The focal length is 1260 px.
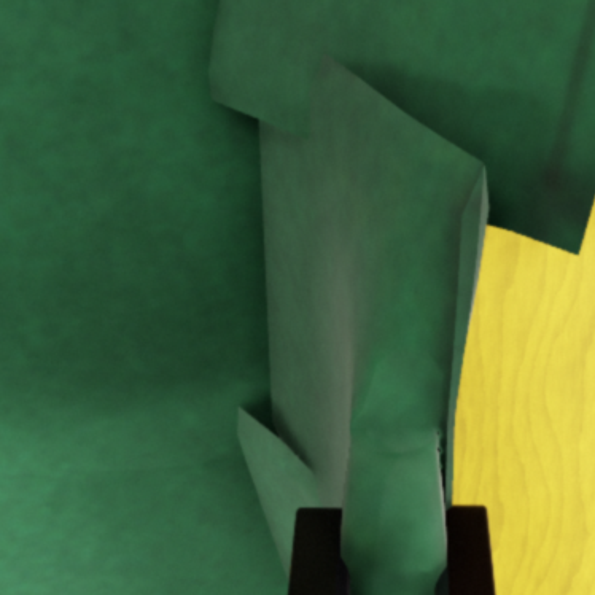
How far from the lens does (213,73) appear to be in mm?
202

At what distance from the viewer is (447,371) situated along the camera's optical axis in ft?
0.479

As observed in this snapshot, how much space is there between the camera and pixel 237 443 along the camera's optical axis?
0.772 ft

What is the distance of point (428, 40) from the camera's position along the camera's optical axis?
162 millimetres

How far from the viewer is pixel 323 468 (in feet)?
0.674

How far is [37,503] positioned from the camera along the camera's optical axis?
0.230 m

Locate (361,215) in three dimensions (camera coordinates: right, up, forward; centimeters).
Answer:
(0.8, 1.1, 16.3)

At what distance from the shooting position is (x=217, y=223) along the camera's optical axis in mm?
215

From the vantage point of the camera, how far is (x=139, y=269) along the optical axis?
21.5cm

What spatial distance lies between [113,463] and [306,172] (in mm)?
73

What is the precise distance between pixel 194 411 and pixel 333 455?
4.1cm

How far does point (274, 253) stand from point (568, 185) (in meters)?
0.076

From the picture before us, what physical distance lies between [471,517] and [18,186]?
9.5 cm

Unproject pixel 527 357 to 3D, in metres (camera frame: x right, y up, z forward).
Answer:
(0.047, -0.012, 0.259)

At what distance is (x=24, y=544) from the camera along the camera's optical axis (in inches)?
9.19

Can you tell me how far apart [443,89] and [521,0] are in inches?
0.61

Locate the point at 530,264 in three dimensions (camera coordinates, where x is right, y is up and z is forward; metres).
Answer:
(0.046, 0.006, 0.249)

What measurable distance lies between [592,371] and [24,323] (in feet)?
0.394
